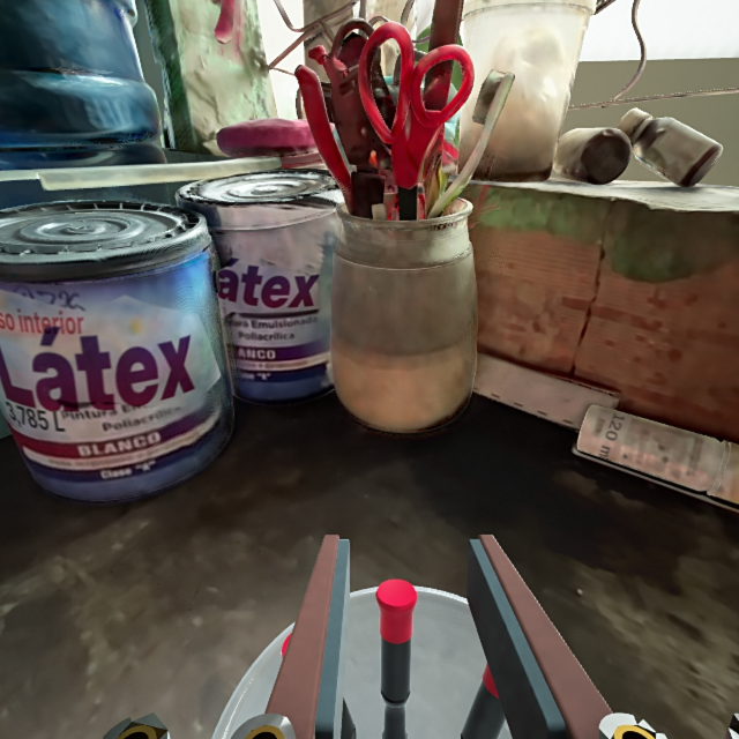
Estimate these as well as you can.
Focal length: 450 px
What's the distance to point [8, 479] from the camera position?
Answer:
0.370 meters or so.
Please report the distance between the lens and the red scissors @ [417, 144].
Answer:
About 0.294 meters from the camera.
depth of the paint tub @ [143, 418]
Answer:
It's about 0.328 meters away.
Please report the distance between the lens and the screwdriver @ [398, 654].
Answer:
That's 0.155 meters.
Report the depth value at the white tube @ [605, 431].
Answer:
It's about 0.372 meters away.
